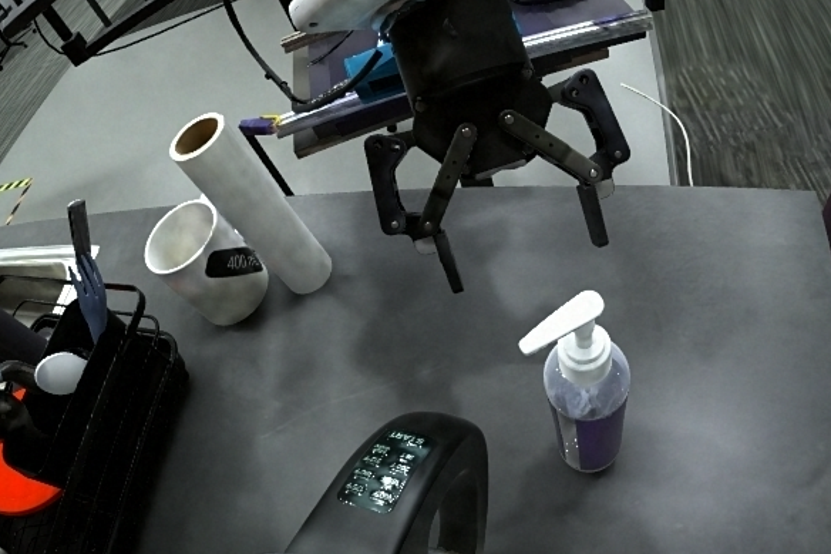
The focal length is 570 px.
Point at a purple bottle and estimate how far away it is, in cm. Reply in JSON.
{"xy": [584, 410], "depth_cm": 28.2}
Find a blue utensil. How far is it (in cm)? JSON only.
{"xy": [91, 306], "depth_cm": 38.1}
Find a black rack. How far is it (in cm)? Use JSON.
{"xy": [123, 529], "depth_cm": 43.9}
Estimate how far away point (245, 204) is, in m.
0.447
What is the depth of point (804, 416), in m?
0.368
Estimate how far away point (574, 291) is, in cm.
48.2
